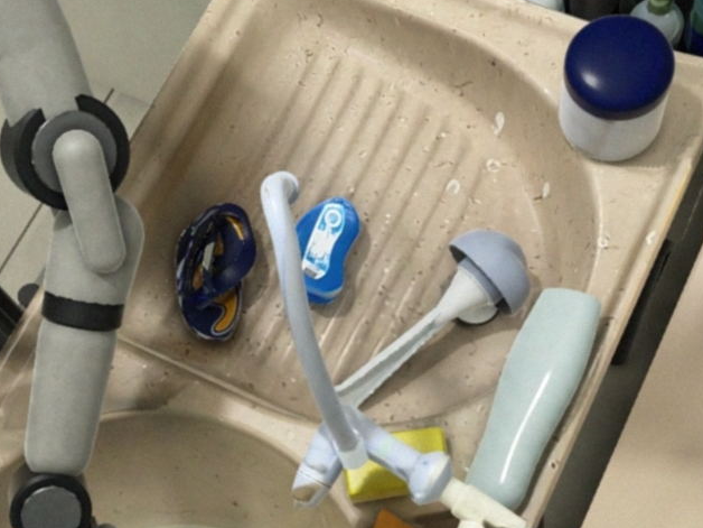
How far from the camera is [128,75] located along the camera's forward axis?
7.382ft

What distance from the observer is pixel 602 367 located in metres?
1.074

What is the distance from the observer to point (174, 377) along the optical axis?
1129 millimetres

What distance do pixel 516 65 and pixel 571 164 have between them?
0.370 ft

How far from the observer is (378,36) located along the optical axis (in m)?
1.294

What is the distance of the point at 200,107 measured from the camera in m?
1.245

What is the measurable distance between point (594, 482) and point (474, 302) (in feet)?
2.851

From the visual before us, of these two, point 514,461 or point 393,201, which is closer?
point 514,461

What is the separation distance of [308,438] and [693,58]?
515 mm

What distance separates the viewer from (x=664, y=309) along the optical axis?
6.790 feet

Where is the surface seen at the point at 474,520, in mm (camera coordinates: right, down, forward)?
(95, 199, 944)

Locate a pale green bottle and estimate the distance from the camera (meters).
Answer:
(553,369), 1.039 meters

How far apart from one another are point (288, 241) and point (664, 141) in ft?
1.665

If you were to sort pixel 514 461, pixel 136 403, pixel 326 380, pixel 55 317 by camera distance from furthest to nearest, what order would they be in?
pixel 136 403 > pixel 514 461 > pixel 55 317 > pixel 326 380

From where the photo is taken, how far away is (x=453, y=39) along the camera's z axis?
124.8 cm

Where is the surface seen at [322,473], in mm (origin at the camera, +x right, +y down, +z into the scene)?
(-22, 163, 950)

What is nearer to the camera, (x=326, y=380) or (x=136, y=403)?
(x=326, y=380)

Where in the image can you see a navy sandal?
(204, 274)

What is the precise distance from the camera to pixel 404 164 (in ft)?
4.224
